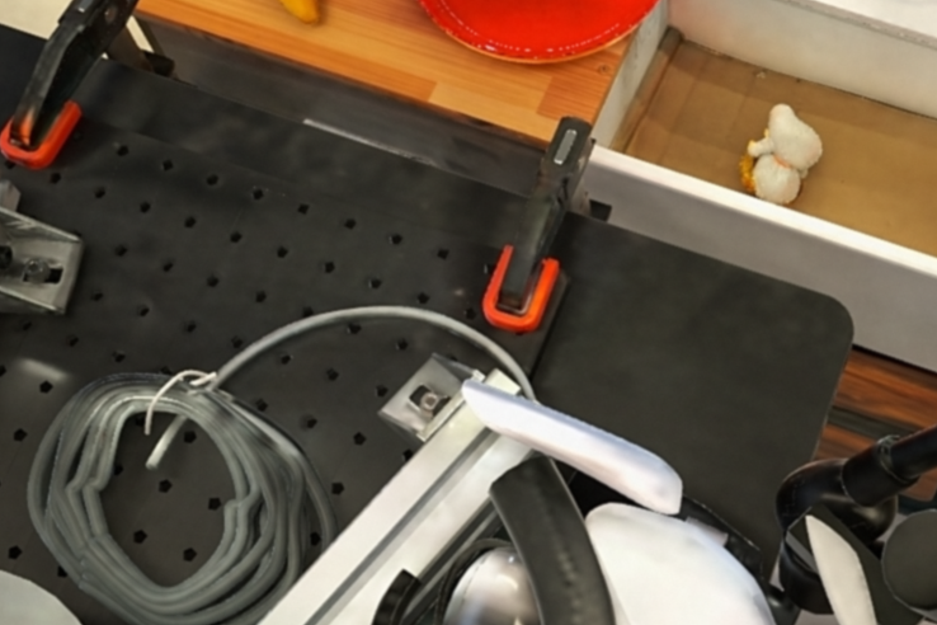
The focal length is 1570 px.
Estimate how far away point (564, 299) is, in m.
0.773
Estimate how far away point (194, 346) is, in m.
0.755
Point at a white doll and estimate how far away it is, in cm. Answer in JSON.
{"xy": [791, 154], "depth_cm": 106.2}
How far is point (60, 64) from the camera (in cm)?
78.6
